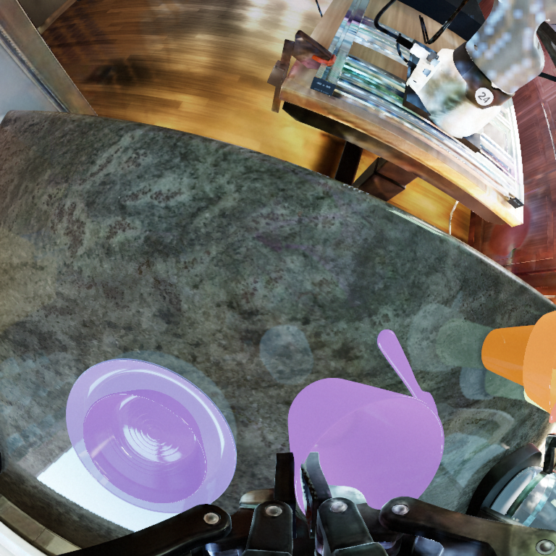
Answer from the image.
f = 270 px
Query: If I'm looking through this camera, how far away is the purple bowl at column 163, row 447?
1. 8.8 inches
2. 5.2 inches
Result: 1.
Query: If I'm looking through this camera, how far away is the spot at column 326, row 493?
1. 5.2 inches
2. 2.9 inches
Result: 2.
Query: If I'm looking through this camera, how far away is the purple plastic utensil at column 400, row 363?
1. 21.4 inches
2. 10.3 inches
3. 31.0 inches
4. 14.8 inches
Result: 2.
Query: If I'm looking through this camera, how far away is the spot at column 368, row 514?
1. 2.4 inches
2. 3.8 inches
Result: 1.
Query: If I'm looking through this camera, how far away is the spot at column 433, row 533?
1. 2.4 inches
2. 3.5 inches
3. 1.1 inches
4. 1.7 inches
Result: 4.
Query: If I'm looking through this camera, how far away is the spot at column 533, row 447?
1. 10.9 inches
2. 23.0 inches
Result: 1.
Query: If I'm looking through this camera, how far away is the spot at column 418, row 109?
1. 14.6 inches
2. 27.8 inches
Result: 1.
